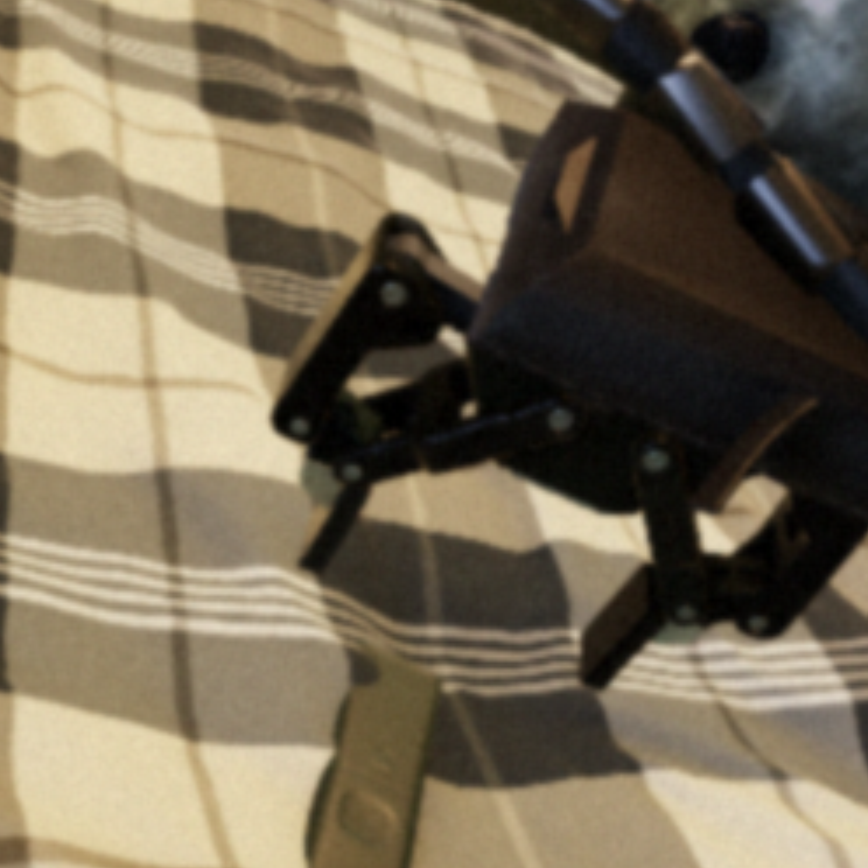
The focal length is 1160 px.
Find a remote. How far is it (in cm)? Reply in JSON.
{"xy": [390, 757], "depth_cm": 51.0}
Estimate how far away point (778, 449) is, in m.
0.18
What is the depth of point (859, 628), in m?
0.67
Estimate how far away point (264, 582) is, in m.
0.55
